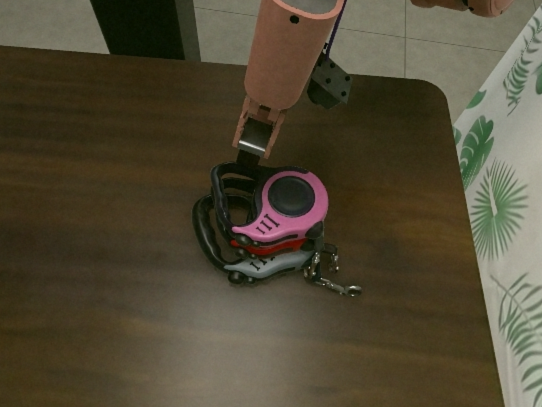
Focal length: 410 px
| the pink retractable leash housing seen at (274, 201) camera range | 41.1 cm |
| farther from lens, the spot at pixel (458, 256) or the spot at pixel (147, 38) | the spot at pixel (147, 38) |
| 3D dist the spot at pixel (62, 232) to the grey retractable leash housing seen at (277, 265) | 26.2 cm |
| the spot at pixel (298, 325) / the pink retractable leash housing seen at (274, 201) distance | 14.2 cm |
